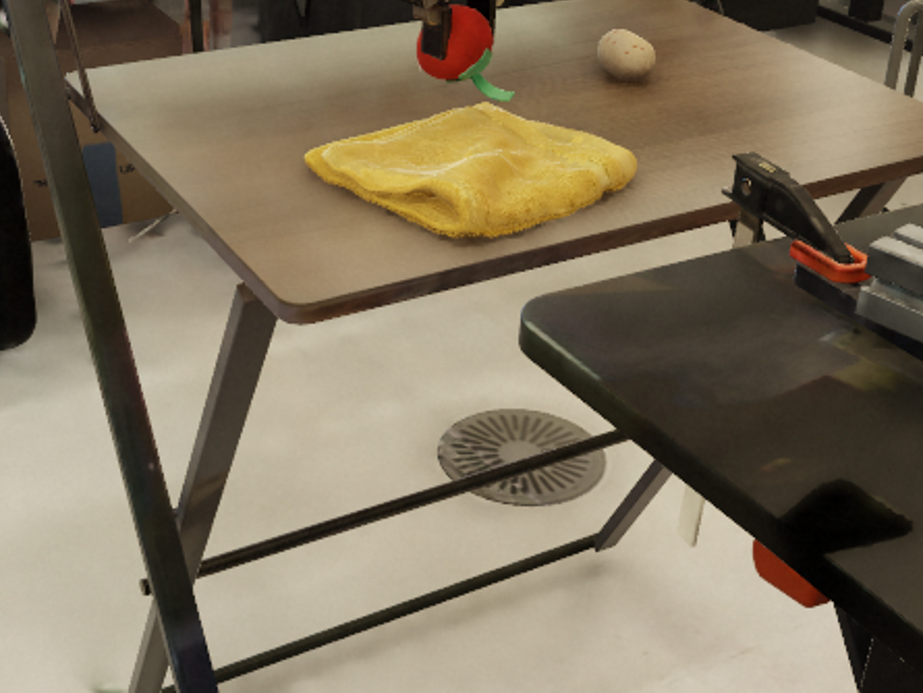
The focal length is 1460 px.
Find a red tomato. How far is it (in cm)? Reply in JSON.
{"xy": [471, 54], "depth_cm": 101.4}
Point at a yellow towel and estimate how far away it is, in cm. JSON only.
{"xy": [455, 187], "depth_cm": 96.1}
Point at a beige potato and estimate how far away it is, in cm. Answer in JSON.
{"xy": [633, 63], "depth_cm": 124.2}
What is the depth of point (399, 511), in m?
1.419
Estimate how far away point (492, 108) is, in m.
1.127
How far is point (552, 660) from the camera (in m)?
1.633
